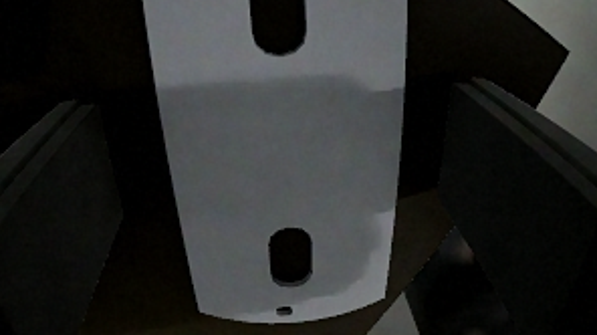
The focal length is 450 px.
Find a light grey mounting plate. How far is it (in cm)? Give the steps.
Position in the image: (335, 109)
Edge pixels: (159, 105), (402, 105)
Apparent size = 402 − 159 = 243 px
True size ≈ 4.2 cm
Distance from the camera = focal length × true size ÷ apparent size = 450 × 4.2 ÷ 243 = 7.8 cm
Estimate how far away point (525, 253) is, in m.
0.050
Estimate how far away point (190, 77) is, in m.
0.073
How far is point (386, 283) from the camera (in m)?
0.098
